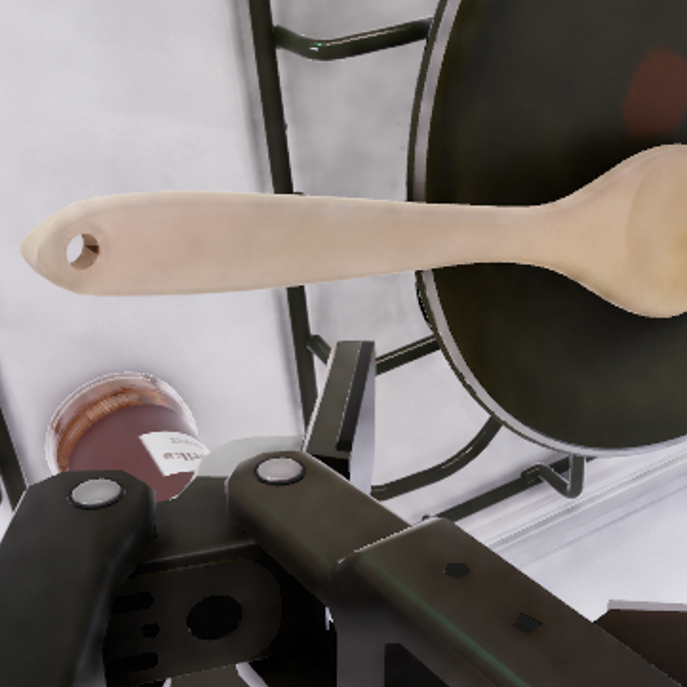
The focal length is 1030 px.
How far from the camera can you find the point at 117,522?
0.351 feet

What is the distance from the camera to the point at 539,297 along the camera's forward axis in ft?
1.281

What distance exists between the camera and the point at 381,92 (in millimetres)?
388

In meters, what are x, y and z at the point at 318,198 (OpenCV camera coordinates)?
(-0.006, -0.036, 0.259)

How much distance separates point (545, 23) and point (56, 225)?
200 mm

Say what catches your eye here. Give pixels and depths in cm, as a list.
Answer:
- wooden spatula (261,242): 24.8 cm

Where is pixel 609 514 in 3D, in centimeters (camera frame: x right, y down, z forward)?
(13.4, 8.6, 50.6)

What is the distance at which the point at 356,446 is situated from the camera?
131mm

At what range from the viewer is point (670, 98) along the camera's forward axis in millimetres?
381

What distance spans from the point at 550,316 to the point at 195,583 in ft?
0.987

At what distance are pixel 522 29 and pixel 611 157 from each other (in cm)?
6.8

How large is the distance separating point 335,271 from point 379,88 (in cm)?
14.2

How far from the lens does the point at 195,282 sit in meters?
0.237

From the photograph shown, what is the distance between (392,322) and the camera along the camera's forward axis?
436 millimetres

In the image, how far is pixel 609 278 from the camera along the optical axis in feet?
1.205
